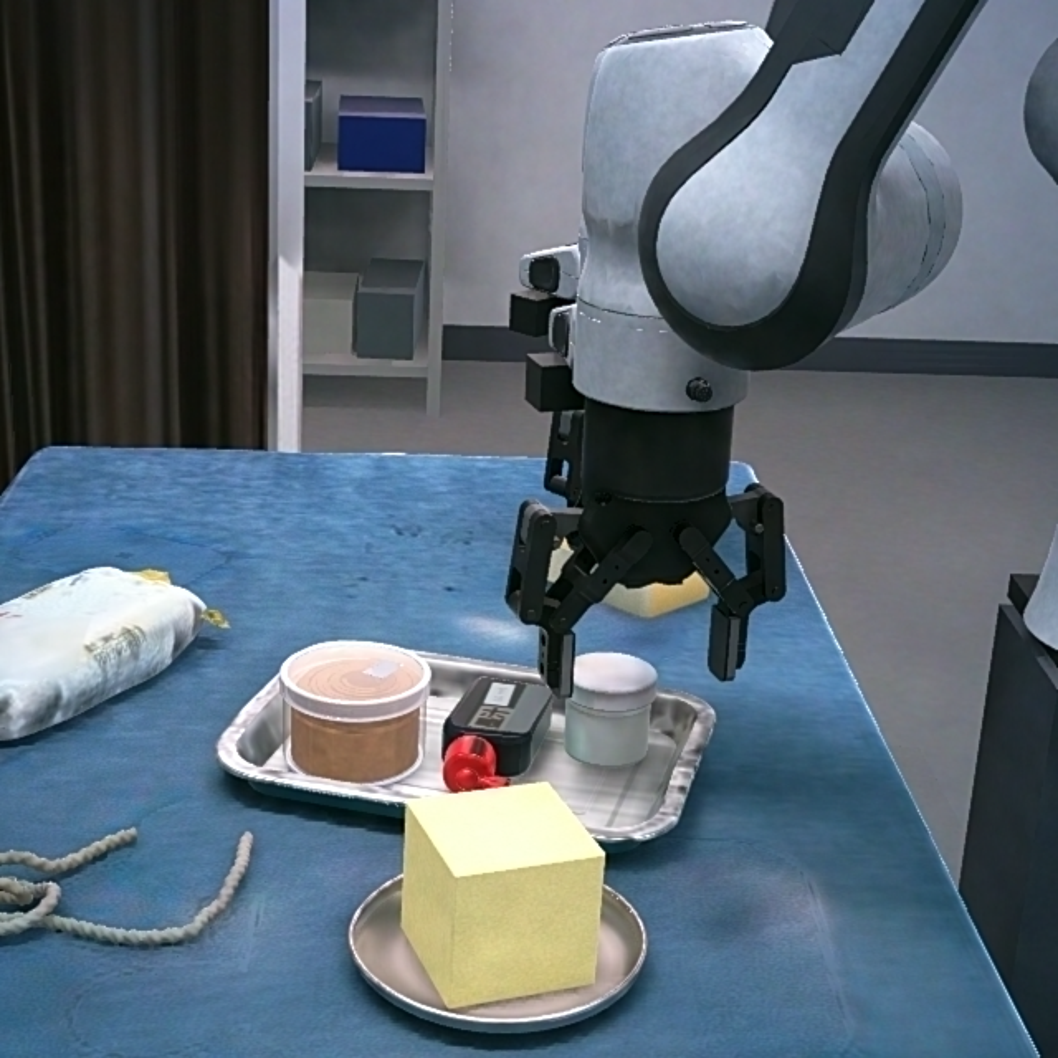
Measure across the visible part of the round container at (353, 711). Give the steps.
True size: about 7.8 cm
Opposite edges: (282, 706), (426, 718)
Size in the image = sqrt((426 - 282)^2 + (718 - 706)^2) = 144 px
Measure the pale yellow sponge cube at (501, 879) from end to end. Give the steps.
True size: about 9.5 cm
Opposite edges: (490, 788), (516, 996)
Size in the image = sqrt((516 - 490)^2 + (996 - 788)^2) = 210 px
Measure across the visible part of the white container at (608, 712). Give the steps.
True size: about 6.7 cm
Opposite edges: (600, 766), (617, 653)
Size in the image = sqrt((617 - 600)^2 + (766 - 653)^2) = 114 px
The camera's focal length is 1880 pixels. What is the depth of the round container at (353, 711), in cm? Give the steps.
Distance = focal length * true size / size in the image = 1880 * 7.8 / 144 = 101.8 cm
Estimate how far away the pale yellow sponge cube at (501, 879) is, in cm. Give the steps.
Distance = focal length * true size / size in the image = 1880 * 9.5 / 210 = 85.0 cm
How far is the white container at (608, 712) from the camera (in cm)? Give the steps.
Distance = focal length * true size / size in the image = 1880 * 6.7 / 114 = 110.5 cm
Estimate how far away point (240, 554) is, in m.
1.33
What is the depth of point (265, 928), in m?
0.88
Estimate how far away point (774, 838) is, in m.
0.98
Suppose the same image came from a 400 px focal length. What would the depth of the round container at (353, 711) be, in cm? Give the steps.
Distance = focal length * true size / size in the image = 400 * 7.8 / 144 = 21.7 cm
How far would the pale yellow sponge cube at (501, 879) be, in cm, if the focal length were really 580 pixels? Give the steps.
Distance = focal length * true size / size in the image = 580 * 9.5 / 210 = 26.2 cm
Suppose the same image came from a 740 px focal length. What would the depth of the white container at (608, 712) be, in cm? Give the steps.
Distance = focal length * true size / size in the image = 740 * 6.7 / 114 = 43.5 cm
